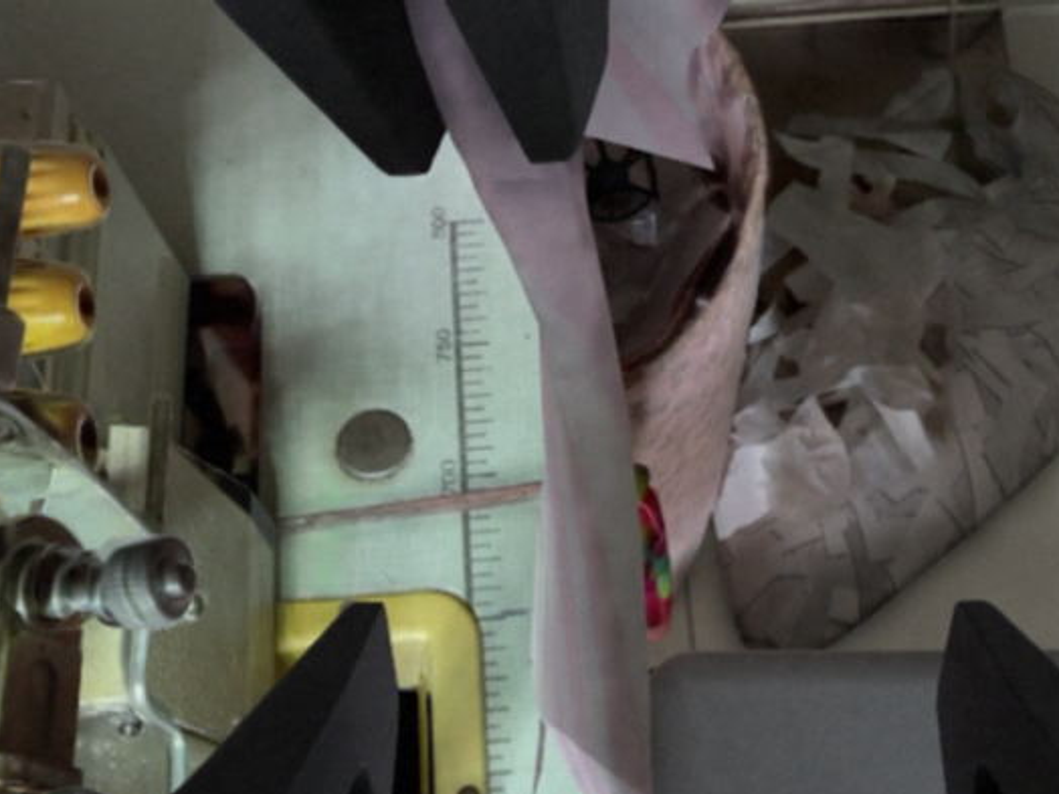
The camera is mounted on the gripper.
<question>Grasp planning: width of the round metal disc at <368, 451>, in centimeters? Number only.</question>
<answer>2.4</answer>
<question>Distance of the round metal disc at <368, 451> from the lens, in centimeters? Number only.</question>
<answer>46.1</answer>
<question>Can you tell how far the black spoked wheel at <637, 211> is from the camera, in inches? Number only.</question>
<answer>29.8</answer>
